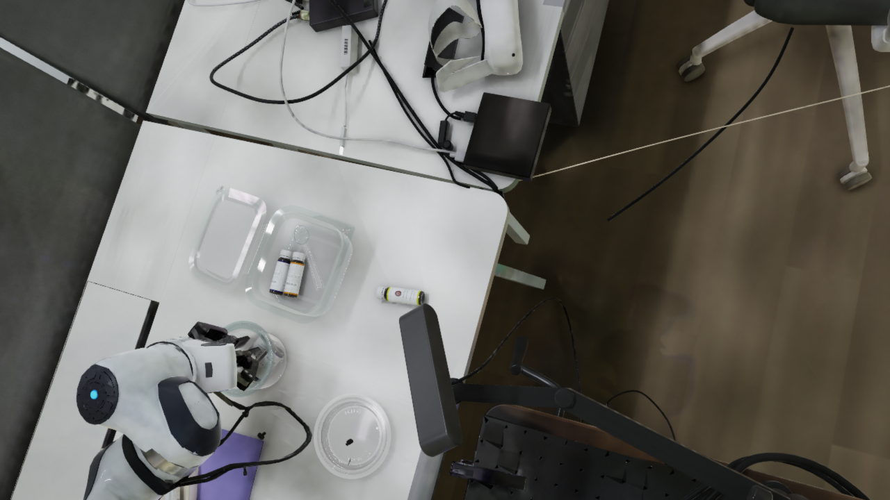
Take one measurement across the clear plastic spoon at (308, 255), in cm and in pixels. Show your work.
Actual span ≈ 12.4 cm
Edges: (298, 225), (319, 289)
Span in pixels = √((319 − 298)² + (289 − 225)²) = 67 px
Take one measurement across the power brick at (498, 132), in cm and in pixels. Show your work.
Actual span ≈ 13.4 cm
Edges: (490, 173), (506, 95)
Span in pixels = √((506 − 490)² + (173 − 95)²) = 80 px
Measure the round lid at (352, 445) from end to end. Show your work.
Actual span ≈ 13.4 cm
Edges: (352, 393), (352, 478)
Span in pixels = 478 − 393 = 85 px
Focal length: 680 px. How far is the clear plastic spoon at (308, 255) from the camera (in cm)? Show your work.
Depth = focal length × actual span ÷ span in pixels = 680 × 12.4 ÷ 67 = 125.9 cm
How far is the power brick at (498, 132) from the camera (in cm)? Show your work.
Depth = focal length × actual span ÷ span in pixels = 680 × 13.4 ÷ 80 = 113.9 cm
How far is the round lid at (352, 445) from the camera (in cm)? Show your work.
Depth = focal length × actual span ÷ span in pixels = 680 × 13.4 ÷ 85 = 107.2 cm
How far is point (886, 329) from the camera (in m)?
1.583
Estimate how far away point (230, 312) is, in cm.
122.0
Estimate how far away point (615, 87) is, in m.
1.869
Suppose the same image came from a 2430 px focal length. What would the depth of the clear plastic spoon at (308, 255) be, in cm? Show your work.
Depth = focal length × actual span ÷ span in pixels = 2430 × 12.4 ÷ 67 = 449.7 cm
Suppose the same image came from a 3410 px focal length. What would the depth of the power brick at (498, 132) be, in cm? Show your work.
Depth = focal length × actual span ÷ span in pixels = 3410 × 13.4 ÷ 80 = 571.2 cm
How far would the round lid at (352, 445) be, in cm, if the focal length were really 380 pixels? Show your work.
Depth = focal length × actual span ÷ span in pixels = 380 × 13.4 ÷ 85 = 59.9 cm
